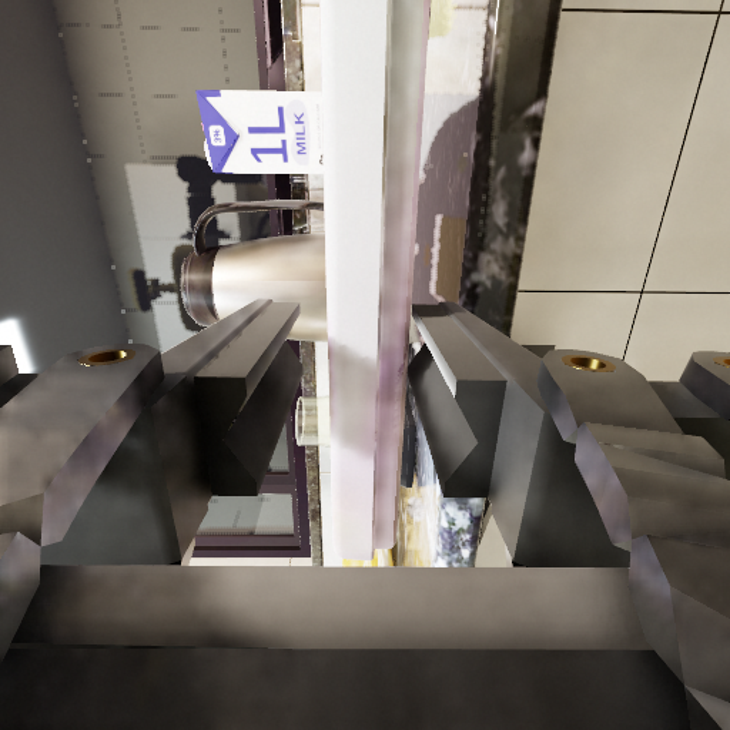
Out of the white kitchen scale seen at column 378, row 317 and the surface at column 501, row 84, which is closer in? white kitchen scale seen at column 378, row 317
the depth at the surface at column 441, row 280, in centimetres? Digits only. 18.0
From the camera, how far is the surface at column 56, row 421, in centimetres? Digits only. 3.2
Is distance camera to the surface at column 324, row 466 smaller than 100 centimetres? yes
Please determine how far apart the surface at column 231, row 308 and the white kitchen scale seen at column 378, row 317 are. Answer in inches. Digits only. 15.6
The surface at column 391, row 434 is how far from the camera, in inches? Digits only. 4.1
